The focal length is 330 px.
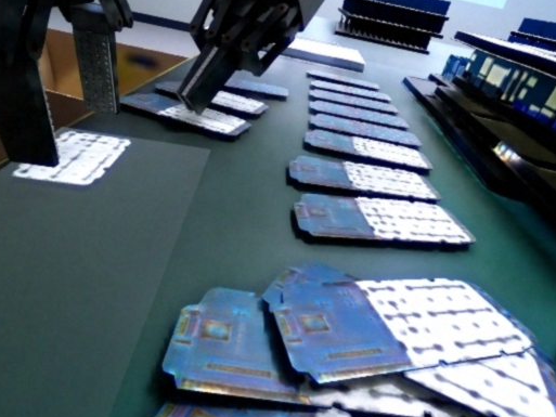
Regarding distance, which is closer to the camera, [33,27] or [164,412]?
[164,412]

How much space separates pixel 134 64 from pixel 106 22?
3.789 feet

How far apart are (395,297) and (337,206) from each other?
84 mm

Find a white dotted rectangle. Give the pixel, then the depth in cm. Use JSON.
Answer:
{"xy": [414, 216], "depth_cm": 23.3}

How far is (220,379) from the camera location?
0.11m

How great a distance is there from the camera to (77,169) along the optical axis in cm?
21.6

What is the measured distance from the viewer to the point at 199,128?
29.6 centimetres

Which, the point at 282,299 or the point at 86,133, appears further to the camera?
the point at 86,133

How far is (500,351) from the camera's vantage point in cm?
14.1

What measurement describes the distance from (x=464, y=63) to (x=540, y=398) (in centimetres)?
63.4

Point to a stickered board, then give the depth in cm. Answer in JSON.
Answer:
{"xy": [403, 310], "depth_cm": 15.1}

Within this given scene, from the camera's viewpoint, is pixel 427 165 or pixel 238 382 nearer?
pixel 238 382

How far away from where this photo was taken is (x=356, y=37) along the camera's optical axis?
1.12m

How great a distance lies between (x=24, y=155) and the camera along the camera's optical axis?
179 mm

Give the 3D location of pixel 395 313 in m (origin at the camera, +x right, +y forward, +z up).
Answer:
(0.053, 0.148, -0.047)

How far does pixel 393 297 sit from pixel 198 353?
9.3cm

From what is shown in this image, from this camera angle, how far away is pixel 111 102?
24.7 centimetres

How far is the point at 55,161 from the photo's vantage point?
183 mm

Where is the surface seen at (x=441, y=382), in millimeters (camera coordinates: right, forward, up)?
(61, 122, -65)
